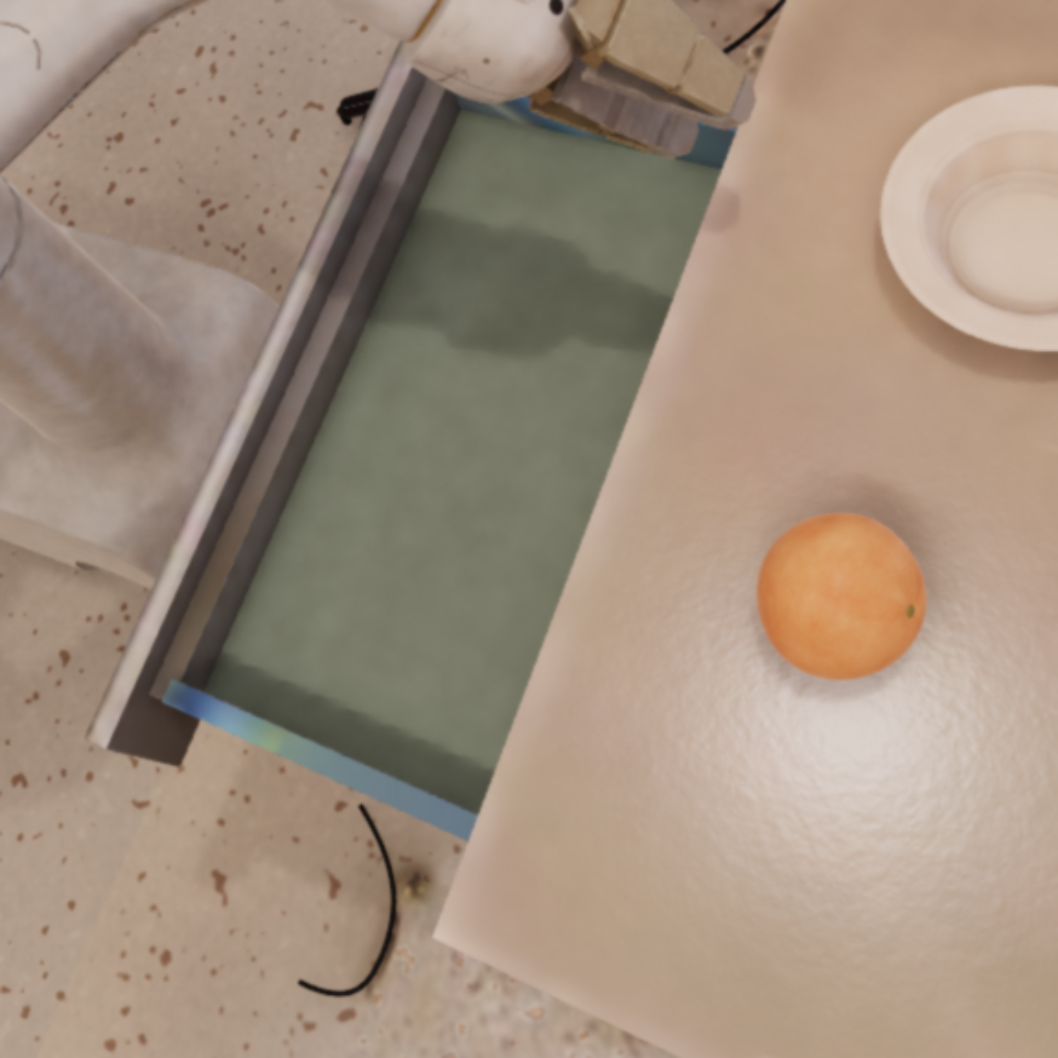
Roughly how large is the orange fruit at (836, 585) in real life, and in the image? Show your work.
True size ~ 7.8 cm
Edges: (814, 517), (867, 675)
Size in pixels = sqrt((867 - 814)**2 + (675 - 517)**2) = 167 px
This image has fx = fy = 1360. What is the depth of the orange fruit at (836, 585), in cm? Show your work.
Depth = focal length * true size / size in pixels = 1360 * 7.8 / 167 = 63.5 cm
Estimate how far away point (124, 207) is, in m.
1.956
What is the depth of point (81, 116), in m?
2.038
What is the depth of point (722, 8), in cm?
180.0
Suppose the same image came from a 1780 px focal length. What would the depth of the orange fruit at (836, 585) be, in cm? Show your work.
Depth = focal length * true size / size in pixels = 1780 * 7.8 / 167 = 83.1 cm
